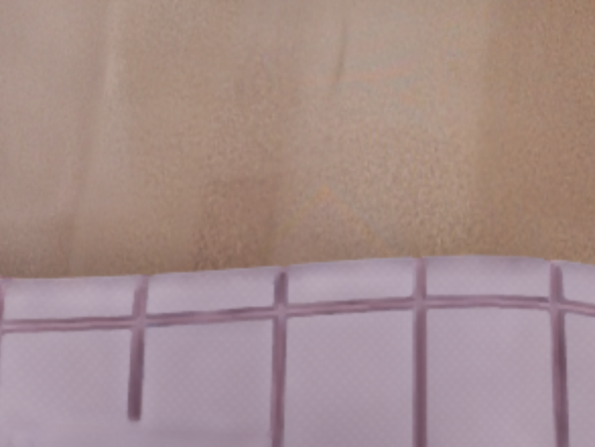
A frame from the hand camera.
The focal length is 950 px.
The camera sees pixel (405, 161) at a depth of 229 mm.
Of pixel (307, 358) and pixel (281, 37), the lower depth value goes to pixel (307, 358).
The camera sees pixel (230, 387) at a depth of 162 mm.
